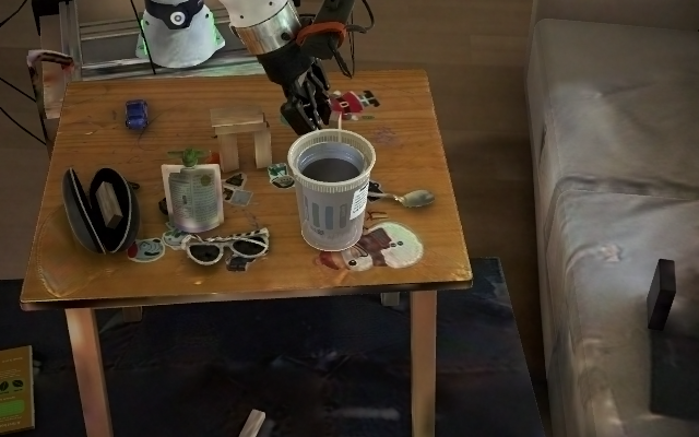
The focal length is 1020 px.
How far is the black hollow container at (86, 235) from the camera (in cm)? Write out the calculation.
Real span ≈ 9.9 cm
Opposite edges: (65, 210), (139, 210)
Span in the image = 139 - 65 = 74 px
Distance = focal length * real span / span in the image = 1020 * 9.9 / 74 = 136.5 cm
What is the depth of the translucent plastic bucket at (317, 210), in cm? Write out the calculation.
Real span ≈ 16.7 cm
Opposite edges: (326, 129), (348, 247)
Span in the image = sqrt((348 - 326)^2 + (247 - 129)^2) = 120 px
Distance = focal length * real span / span in the image = 1020 * 16.7 / 120 = 141.9 cm
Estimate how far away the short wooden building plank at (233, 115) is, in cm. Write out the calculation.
Real span ≈ 7.5 cm
Opposite edges: (211, 118), (263, 113)
Span in the image = sqrt((263 - 211)^2 + (118 - 113)^2) = 52 px
Distance = focal length * real span / span in the image = 1020 * 7.5 / 52 = 147.1 cm
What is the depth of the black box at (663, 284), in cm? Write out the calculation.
Real span ≈ 14.7 cm
Opposite edges: (651, 328), (671, 260)
Span in the image = sqrt((671 - 651)^2 + (328 - 260)^2) = 71 px
Distance = focal length * real span / span in the image = 1020 * 14.7 / 71 = 211.2 cm
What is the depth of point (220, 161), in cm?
156.1
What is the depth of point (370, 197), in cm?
150.3
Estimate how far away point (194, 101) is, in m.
1.68
